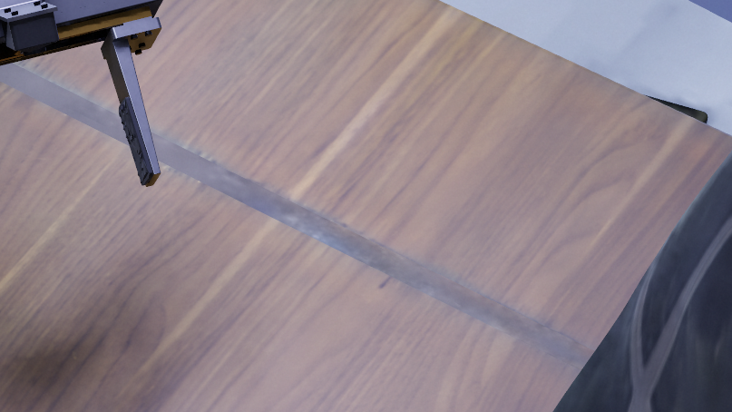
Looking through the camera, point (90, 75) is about 6.7 feet away.
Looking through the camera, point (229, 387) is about 6.2 feet away.
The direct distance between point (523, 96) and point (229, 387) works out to 1.0 feet.
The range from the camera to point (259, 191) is 6.5 feet.
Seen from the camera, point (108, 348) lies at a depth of 6.2 feet.
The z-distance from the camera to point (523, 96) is 6.7 feet.
